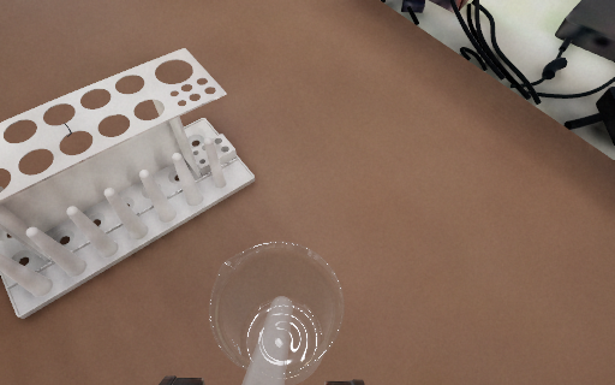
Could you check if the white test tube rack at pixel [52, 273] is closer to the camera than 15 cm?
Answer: nope
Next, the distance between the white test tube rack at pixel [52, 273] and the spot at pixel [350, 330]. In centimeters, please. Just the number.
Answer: 25.4
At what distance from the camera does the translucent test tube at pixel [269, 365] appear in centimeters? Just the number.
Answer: 16.7
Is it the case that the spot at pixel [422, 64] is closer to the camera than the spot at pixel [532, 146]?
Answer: nope
